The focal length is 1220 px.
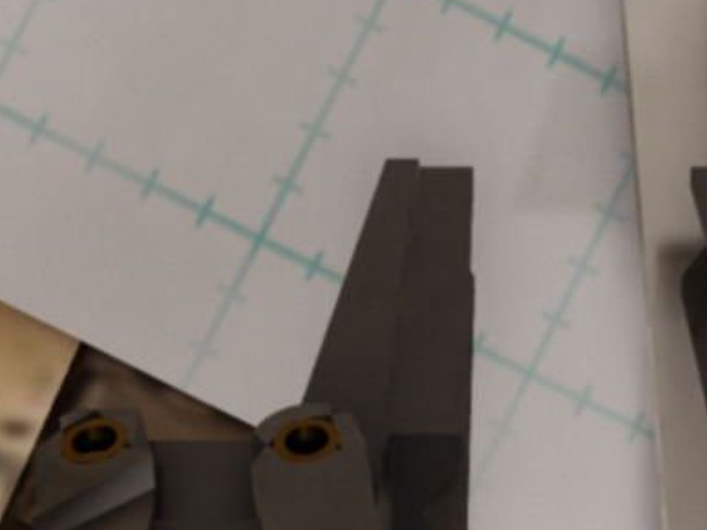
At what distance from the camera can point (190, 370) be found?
0.204 m

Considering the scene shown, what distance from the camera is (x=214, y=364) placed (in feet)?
0.669

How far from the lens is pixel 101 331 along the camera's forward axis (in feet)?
0.671

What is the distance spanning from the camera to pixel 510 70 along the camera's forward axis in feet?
0.656

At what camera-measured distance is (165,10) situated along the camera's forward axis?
202 mm

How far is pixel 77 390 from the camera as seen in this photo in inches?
8.47

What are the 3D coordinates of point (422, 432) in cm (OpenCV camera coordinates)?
(0.7, 1.6, 12.2)

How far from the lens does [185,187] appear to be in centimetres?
20.3

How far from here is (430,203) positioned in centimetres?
16.0

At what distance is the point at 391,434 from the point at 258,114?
92mm

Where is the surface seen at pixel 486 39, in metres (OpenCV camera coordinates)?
(0.022, -0.037, 0.200)

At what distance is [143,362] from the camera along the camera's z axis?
205mm

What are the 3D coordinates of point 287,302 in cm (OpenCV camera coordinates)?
(-1.0, 0.6, 20.3)
